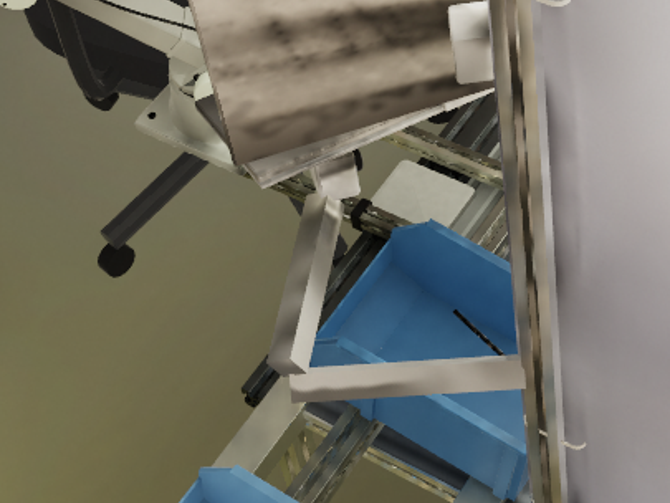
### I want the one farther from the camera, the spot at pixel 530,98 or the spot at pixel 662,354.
The spot at pixel 662,354 is further away.

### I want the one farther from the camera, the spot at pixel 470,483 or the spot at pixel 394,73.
The spot at pixel 470,483 is further away.

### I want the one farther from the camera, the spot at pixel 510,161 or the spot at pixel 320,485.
The spot at pixel 320,485 is further away.

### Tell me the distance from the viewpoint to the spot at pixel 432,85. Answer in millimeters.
The camera is 1152 millimeters from the spot at pixel 432,85.

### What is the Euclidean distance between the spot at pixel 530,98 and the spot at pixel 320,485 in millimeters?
I get 608 millimeters.

